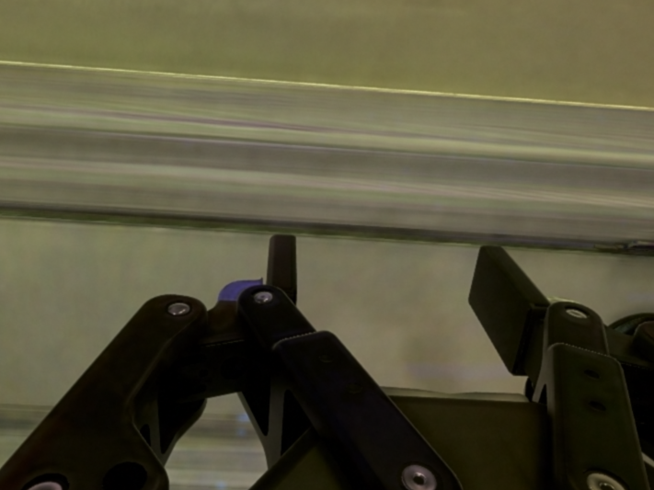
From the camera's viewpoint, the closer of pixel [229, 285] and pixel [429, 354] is pixel [229, 285].
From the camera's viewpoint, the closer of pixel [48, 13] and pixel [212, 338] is pixel [212, 338].
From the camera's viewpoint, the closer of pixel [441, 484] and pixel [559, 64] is pixel [441, 484].
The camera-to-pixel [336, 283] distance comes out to 26.3 centimeters.
